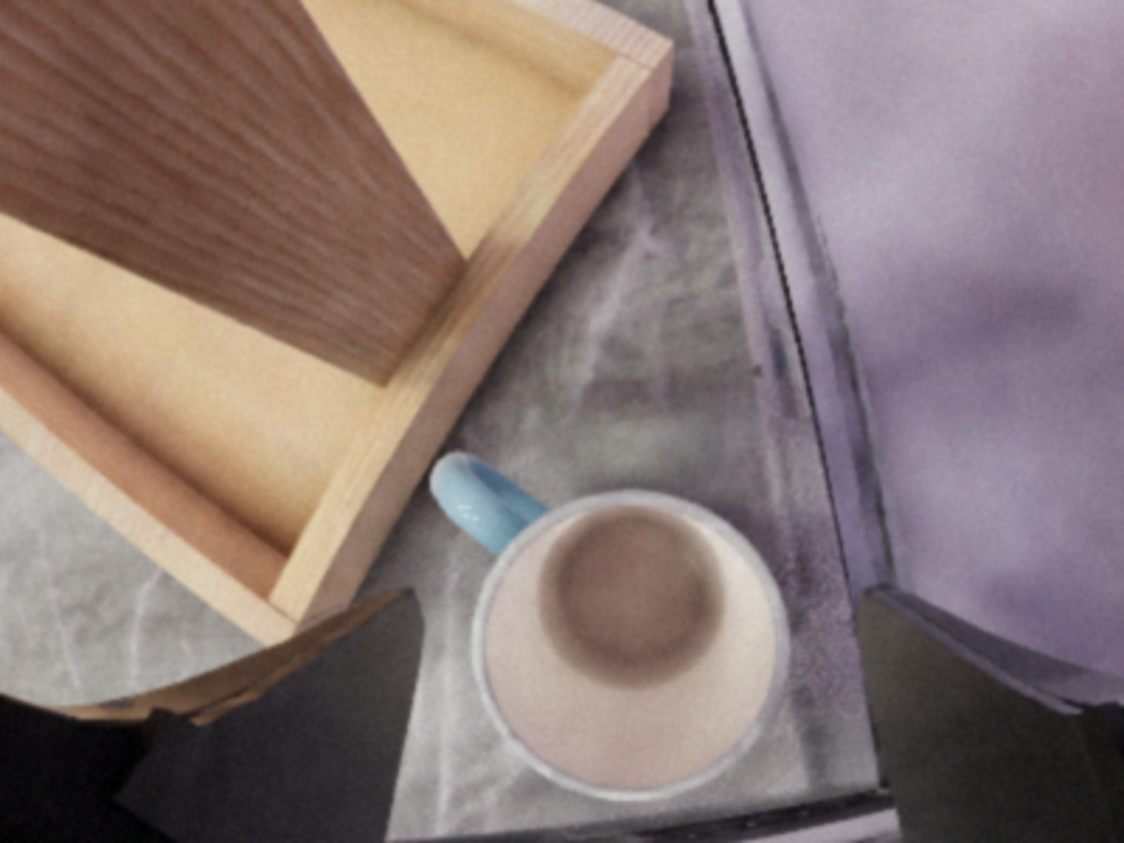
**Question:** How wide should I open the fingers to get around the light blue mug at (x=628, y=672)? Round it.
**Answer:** roughly 0.07 m

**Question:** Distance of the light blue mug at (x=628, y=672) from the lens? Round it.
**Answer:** roughly 0.28 m

